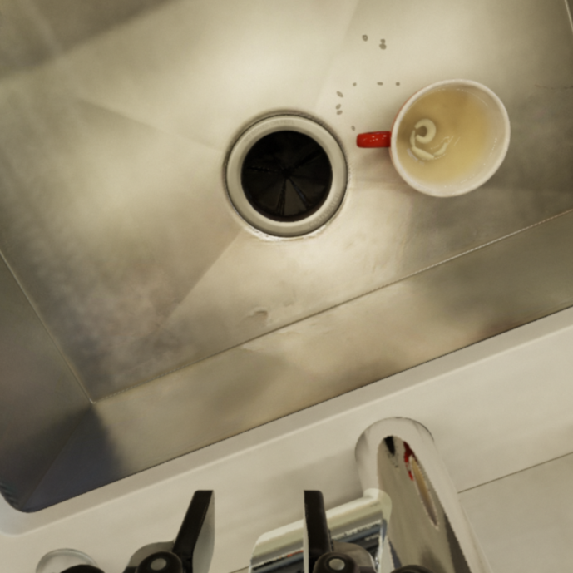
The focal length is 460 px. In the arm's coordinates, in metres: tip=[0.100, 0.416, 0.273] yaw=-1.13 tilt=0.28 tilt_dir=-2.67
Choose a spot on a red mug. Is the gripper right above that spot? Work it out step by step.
Red mug: pixel (475, 125)
Spot straight below the gripper: (272, 266)
Offset right in the image ≈ 0.167 m
Offset up in the image ≈ 0.136 m
Image right, in the arm's axes = (cos(yaw), sin(yaw)) = (cos(-1.13), sin(-1.13)) = (0.427, -0.904)
Image up, in the arm's axes = (-sin(yaw), cos(yaw)) = (0.904, 0.427)
Move = offset right × image right + offset up × image up = 0.167 × (0.427, -0.904) + 0.136 × (0.904, 0.427) = (0.194, -0.093) m
New position = tip + move = (0.100, 0.416) + (0.194, -0.093) = (0.294, 0.323) m
Distance to move = √(0.194² + (-0.093)²) = 0.215 m
Lined up (within 0.02 m)? 0.215 ≥ 0.02, so no
